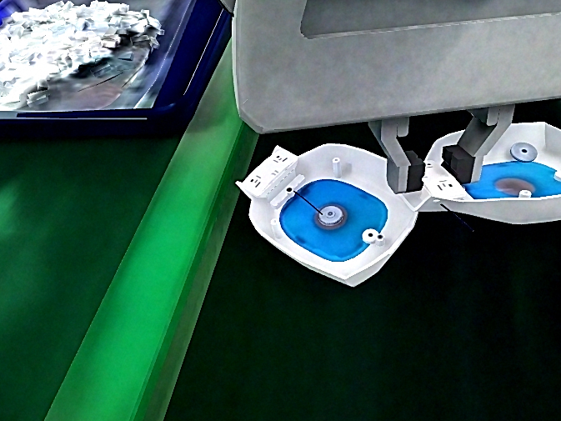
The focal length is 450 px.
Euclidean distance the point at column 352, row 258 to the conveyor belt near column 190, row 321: 10 centimeters
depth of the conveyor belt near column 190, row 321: 26 centimeters
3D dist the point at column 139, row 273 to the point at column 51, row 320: 6 centimeters
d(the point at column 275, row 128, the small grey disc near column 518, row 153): 17 centimeters
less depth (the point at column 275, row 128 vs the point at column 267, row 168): The point at column 275, row 128
